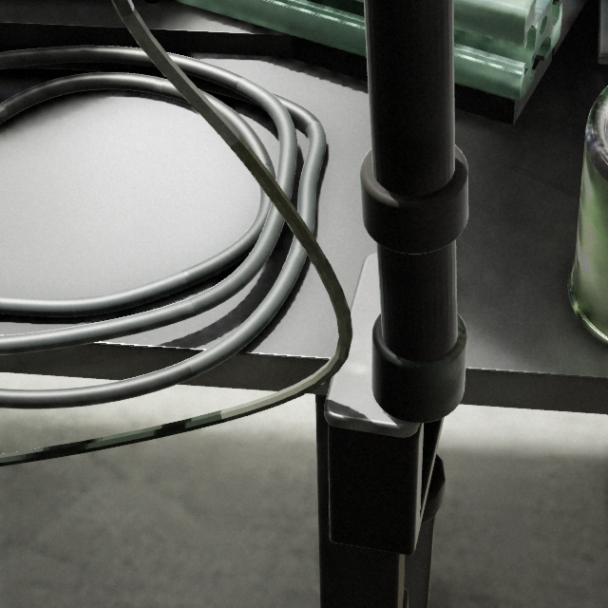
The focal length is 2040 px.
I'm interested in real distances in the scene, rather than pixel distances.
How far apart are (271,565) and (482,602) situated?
18.1 centimetres

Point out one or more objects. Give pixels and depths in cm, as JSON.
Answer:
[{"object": "cable coil", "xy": [257, 237], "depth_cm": 65.7}]

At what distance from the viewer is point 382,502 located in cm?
63.4

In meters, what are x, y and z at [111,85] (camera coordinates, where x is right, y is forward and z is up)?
(-0.067, 0.708, 0.076)

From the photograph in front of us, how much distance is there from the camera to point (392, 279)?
0.563m

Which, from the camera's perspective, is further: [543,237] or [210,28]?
[210,28]

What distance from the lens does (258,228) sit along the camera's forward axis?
2.159 feet

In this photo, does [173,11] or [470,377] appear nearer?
[470,377]

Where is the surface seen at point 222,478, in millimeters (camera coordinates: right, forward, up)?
(-71, 1790, -153)

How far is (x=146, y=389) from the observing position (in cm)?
61.6

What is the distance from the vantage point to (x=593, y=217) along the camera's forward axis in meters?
0.602

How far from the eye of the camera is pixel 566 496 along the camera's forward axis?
1.765m

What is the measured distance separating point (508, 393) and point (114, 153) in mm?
161

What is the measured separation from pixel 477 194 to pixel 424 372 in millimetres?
108

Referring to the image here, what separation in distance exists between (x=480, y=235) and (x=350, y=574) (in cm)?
56.3

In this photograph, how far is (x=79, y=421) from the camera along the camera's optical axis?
1838 mm

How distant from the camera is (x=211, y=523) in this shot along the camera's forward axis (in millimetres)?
1759

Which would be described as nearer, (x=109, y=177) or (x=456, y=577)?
(x=109, y=177)
